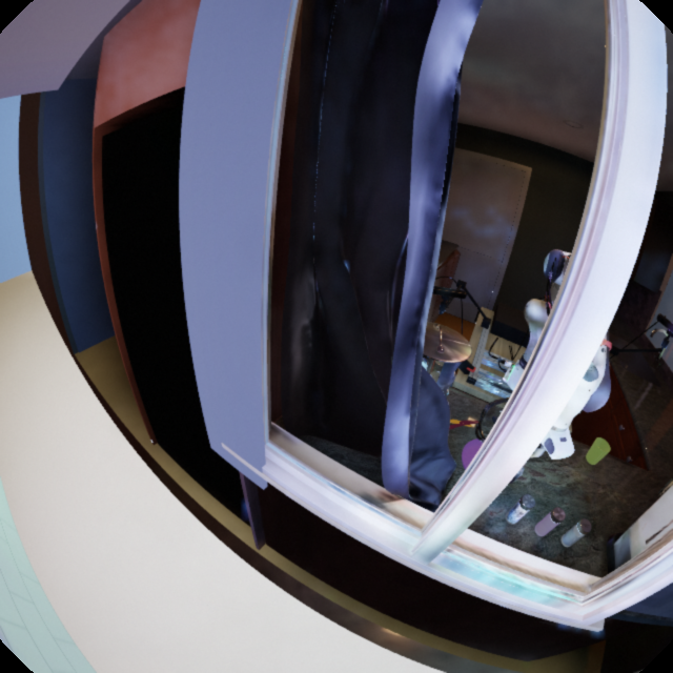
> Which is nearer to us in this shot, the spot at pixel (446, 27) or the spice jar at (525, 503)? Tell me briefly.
The spot at pixel (446, 27), it seems.
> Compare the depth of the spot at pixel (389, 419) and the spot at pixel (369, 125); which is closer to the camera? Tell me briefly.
The nearer one is the spot at pixel (369, 125).
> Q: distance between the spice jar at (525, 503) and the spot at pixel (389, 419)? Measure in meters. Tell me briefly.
It comes to 0.486 m.
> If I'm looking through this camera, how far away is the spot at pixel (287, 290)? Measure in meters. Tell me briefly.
0.567 m.
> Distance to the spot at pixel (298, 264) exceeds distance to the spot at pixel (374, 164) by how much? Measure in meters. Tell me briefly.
Roughly 0.159 m farther from the camera.
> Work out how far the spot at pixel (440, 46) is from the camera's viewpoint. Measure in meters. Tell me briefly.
The spot at pixel (440, 46) sits about 0.231 m away.
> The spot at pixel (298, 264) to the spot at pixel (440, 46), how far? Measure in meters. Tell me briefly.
0.429 m or so.
